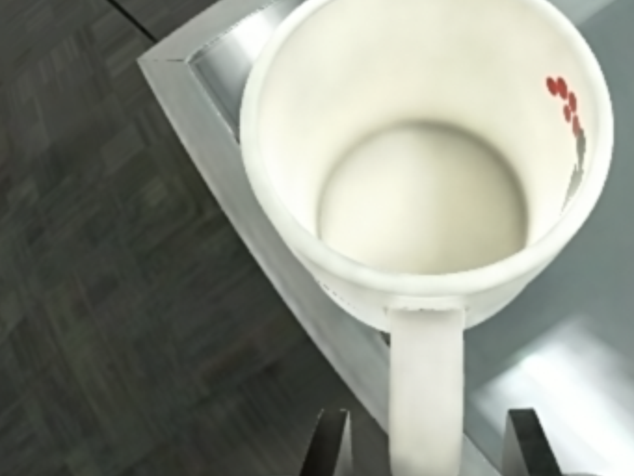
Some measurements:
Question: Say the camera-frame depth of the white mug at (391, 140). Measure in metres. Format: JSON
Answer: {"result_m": 0.206}

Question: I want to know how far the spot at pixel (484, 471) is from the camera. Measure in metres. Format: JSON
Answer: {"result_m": 0.173}

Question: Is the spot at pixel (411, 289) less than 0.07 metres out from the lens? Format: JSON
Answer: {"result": false}

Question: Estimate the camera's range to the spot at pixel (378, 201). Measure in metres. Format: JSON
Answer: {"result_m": 0.200}

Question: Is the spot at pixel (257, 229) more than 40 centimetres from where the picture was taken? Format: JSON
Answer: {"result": false}

